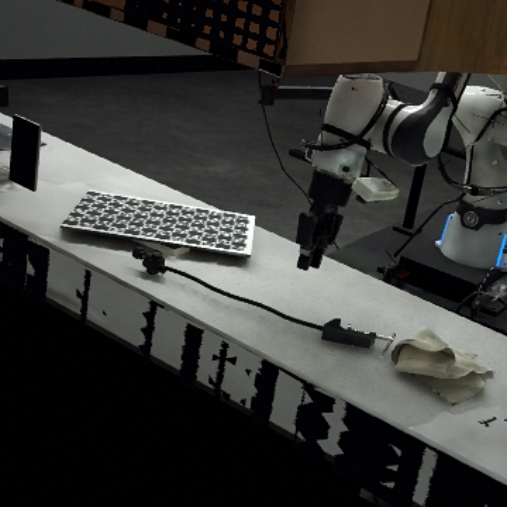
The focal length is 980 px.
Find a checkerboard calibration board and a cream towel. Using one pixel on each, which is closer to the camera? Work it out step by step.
Checkerboard calibration board: pixel (189, 233), depth ≈ 201.7 cm
Cream towel: pixel (441, 361), depth ≈ 164.9 cm
Compare the depths: 164.9 < 201.7
Closer to the camera: cream towel
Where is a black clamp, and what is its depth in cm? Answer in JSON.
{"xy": [347, 335], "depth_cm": 171.2}
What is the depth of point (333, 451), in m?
1.374
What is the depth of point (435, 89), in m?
1.713
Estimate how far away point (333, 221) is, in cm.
173.6
